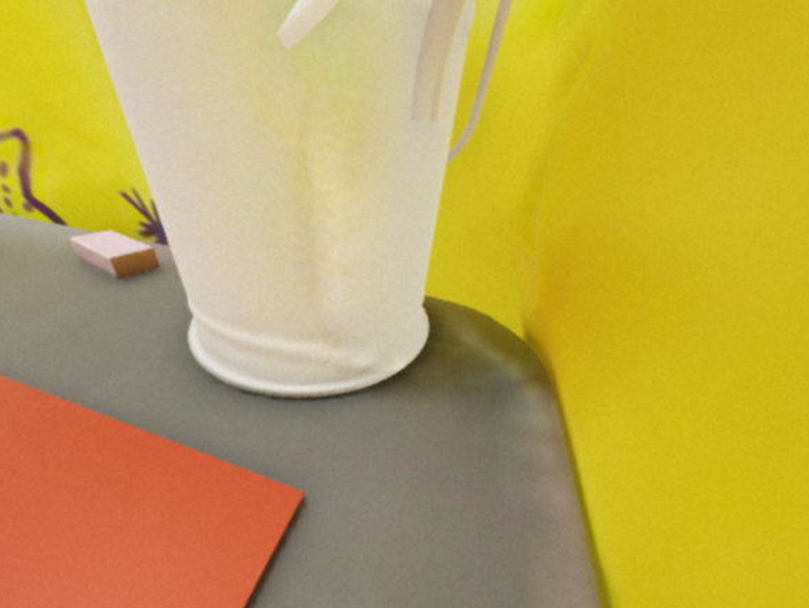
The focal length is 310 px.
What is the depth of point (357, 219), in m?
0.07
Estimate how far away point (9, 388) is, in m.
0.09
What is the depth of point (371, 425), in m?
0.08
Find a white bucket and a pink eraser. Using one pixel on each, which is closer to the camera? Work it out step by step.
White bucket: pixel (275, 89), depth ~ 5.3 cm
Pink eraser: pixel (124, 252), depth ~ 14.7 cm
Depths: 5.3 < 14.7
Closer to the camera: white bucket
